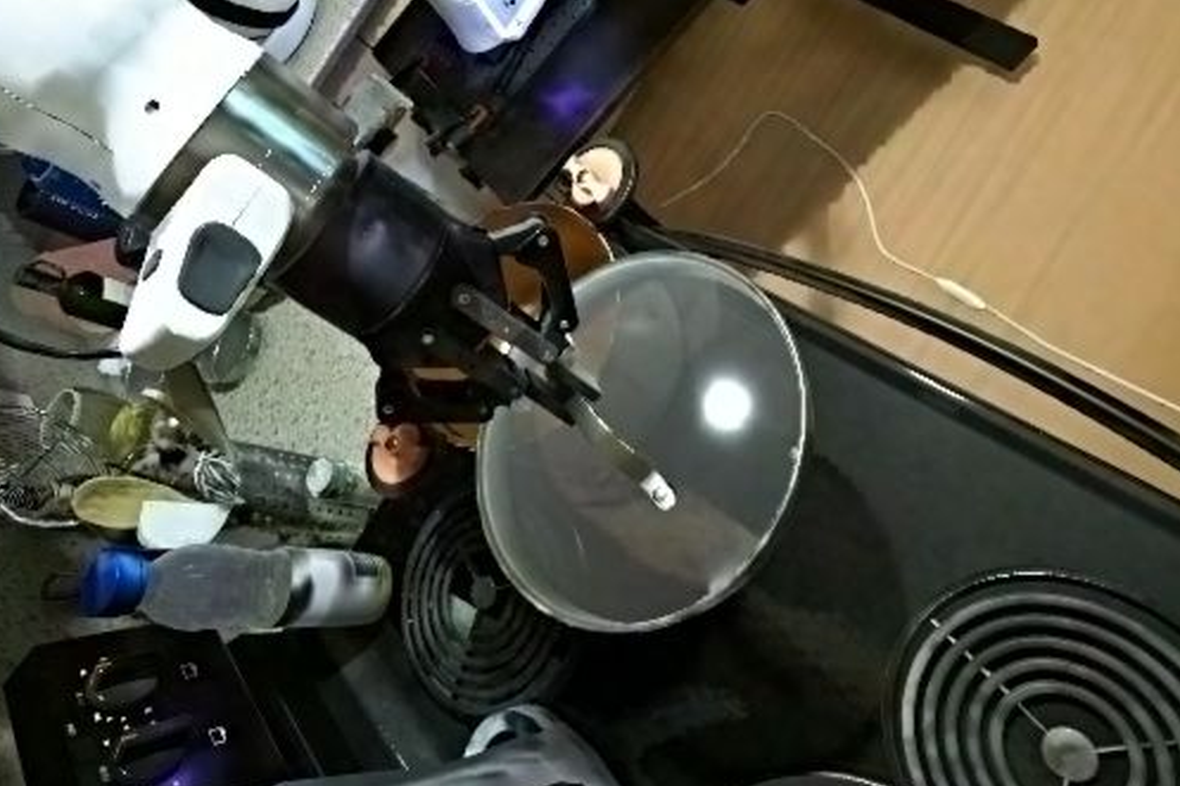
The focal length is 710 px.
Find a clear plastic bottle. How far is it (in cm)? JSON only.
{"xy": [224, 587], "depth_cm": 59.3}
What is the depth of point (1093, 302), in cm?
131.9
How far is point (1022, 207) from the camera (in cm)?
143.7
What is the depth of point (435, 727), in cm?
67.7
